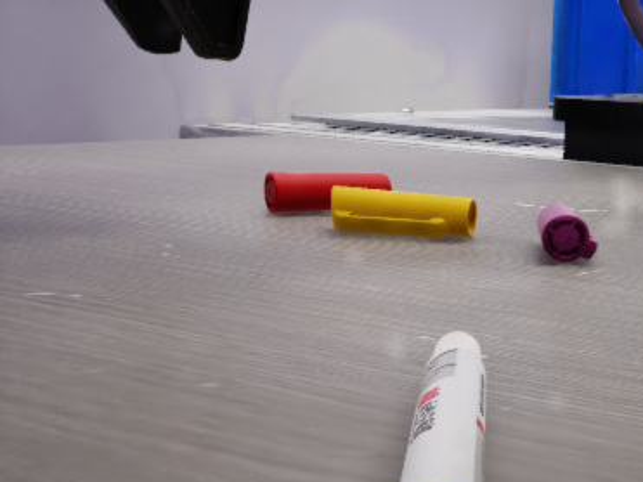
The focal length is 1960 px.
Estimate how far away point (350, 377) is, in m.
0.339
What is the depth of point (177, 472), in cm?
26.7
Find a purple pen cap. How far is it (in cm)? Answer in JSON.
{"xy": [572, 236], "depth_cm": 49.6}
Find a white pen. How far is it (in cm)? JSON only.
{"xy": [456, 403], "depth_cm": 26.8}
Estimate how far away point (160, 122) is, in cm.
96.3
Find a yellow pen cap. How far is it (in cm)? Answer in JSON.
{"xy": [453, 221], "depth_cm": 53.7}
